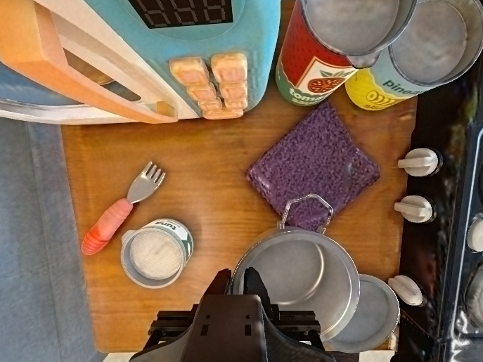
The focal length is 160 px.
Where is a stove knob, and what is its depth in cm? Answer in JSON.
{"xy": [415, 159], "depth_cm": 16.0}
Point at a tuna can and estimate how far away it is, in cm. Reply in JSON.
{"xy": [145, 262], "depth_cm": 17.3}
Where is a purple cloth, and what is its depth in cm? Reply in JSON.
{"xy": [325, 172], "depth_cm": 17.4}
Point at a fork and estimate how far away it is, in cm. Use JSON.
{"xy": [109, 216], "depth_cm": 17.3}
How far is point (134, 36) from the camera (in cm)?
6.4
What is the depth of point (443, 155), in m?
0.15
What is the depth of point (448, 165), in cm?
14.6
